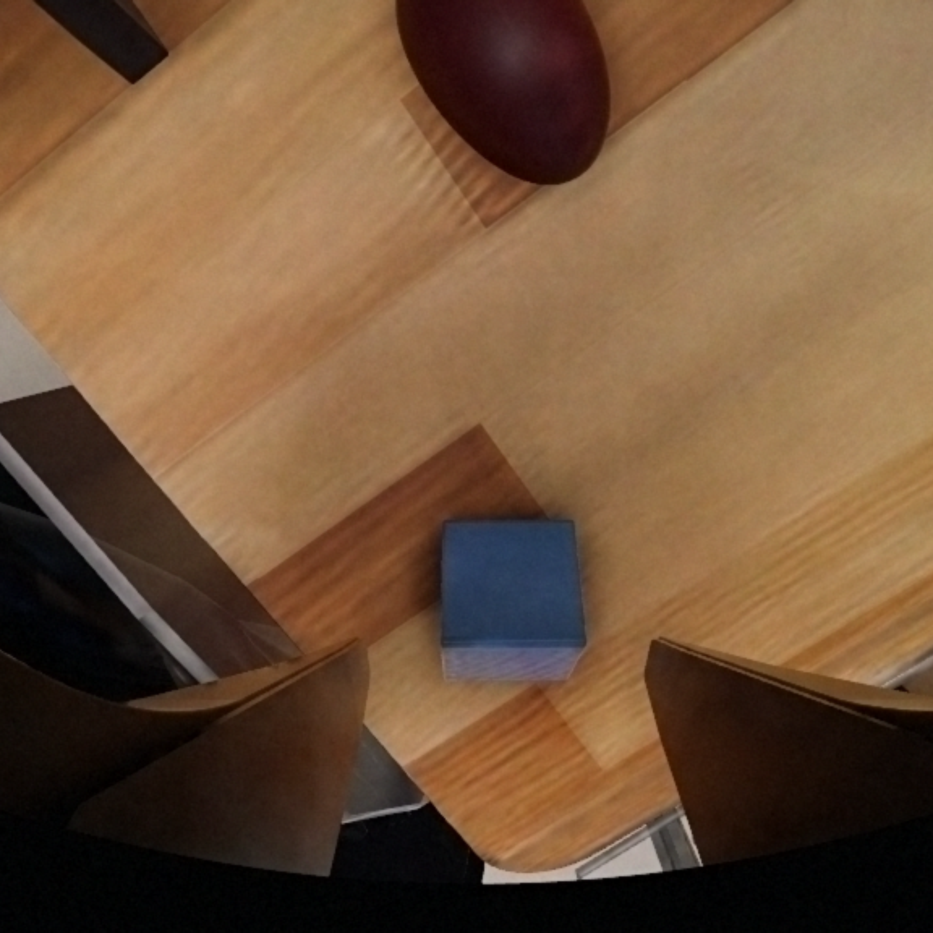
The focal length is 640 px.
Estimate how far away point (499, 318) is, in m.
0.14
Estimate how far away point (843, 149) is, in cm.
12.8
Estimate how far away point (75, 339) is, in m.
0.13
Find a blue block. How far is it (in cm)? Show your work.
Pixel: (515, 564)
Edge pixels: (513, 520), (513, 679)
Apparent span = 679 - 520 = 159 px
Physical span: about 3.7 cm
Depth = focal length * physical span / apparent span = 640 * 3.7 / 159 = 14.9 cm
